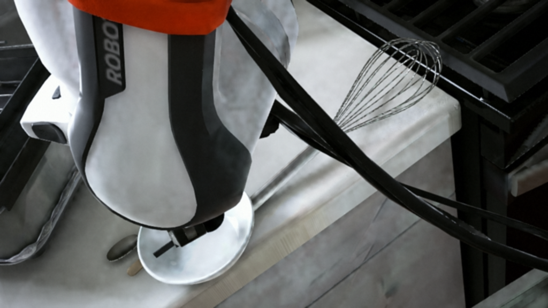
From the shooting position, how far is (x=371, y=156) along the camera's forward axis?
0.667 meters

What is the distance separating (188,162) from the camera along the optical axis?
27.7cm

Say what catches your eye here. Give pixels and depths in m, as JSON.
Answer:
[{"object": "steel wire whisk", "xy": [348, 95], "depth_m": 0.692}, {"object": "metal spoon", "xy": [116, 249], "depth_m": 0.684}, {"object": "black stove grate", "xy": [507, 81], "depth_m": 0.637}]

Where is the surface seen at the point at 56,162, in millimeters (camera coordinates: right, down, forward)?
(-266, 11, 703)

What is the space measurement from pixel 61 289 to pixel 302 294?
29.6 cm

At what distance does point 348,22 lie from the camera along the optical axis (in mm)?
853

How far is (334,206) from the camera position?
2.147 ft

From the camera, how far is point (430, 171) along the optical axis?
2.466 feet

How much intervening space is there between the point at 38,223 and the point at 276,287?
0.966 feet

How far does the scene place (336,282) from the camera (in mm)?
783

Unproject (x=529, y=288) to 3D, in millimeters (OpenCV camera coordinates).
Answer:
(248, 130, 557)

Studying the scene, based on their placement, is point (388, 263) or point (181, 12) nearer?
point (181, 12)

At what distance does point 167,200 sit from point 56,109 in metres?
0.200

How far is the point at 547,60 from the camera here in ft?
2.111

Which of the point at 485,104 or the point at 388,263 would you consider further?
the point at 388,263

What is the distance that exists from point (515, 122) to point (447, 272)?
38.6 cm

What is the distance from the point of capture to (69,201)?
75.9 centimetres

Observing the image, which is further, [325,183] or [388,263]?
[388,263]
